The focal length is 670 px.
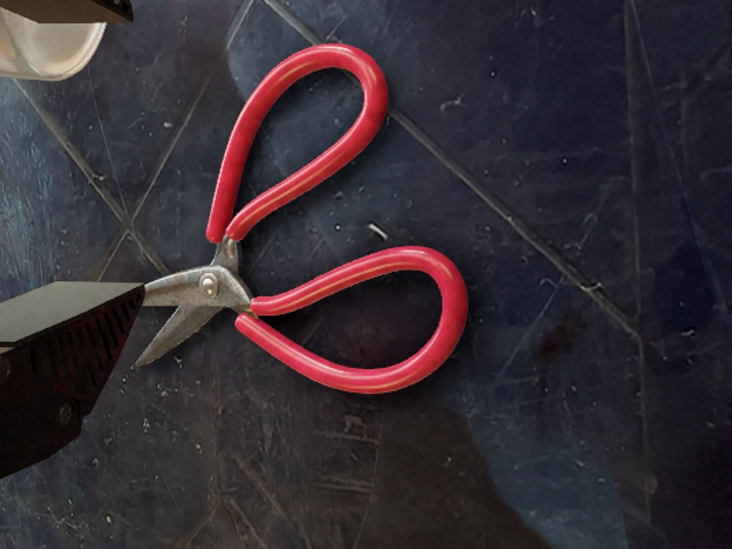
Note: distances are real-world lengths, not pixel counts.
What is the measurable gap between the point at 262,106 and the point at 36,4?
108 millimetres

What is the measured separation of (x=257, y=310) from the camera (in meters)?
0.27

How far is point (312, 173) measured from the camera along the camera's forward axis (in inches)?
9.80

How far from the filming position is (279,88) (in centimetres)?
25.8

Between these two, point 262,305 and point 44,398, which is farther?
point 262,305

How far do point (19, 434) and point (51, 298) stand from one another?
0.160 ft

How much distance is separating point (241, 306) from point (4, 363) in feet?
0.48

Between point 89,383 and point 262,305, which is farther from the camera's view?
point 262,305

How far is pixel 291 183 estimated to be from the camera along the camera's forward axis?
25.4cm

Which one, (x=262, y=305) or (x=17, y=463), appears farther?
(x=262, y=305)

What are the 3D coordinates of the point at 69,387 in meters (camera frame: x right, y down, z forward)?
(-0.070, 0.027, 0.155)

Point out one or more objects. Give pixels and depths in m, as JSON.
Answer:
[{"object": "red handled scissors", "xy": [201, 288], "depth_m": 0.282}]

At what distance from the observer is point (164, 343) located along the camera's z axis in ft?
1.00

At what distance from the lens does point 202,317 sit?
290 millimetres

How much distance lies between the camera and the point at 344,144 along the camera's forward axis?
0.789 feet

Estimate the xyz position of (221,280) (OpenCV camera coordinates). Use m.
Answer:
(-0.060, 0.003, 0.276)

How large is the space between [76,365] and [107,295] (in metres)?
0.03

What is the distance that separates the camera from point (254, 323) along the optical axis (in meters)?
0.27
